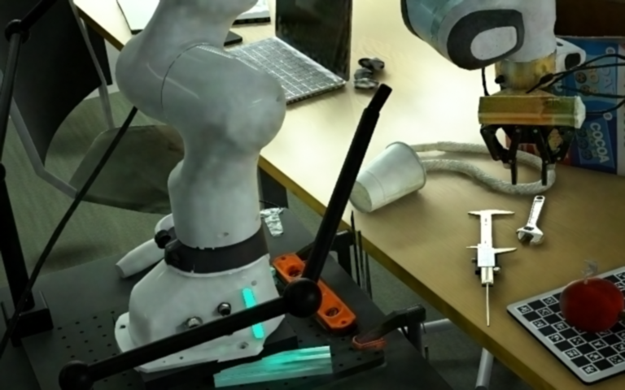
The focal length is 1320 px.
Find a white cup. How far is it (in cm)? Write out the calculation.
Position in the image: (395, 181)
Opposite edges: (375, 157), (394, 200)
Span in pixels = sqrt((394 - 375)**2 + (200 - 157)**2) = 47 px
Actual span ~ 7.6 cm
Distance = focal length * actual span / span in pixels = 1320 * 7.6 / 47 = 213.4 cm
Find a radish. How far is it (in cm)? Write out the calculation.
Position in the image: (600, 311)
Opposite edges: (572, 281), (611, 326)
Span in pixels = sqrt((611 - 572)**2 + (326 - 281)**2) = 60 px
Actual span ~ 7.6 cm
Distance = focal length * actual span / span in pixels = 1320 * 7.6 / 60 = 167.2 cm
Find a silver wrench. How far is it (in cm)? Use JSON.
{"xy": [535, 234], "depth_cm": 196.9}
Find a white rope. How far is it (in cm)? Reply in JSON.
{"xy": [491, 183], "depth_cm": 211.8}
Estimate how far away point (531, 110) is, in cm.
180.2
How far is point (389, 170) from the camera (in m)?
2.082
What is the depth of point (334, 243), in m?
1.913
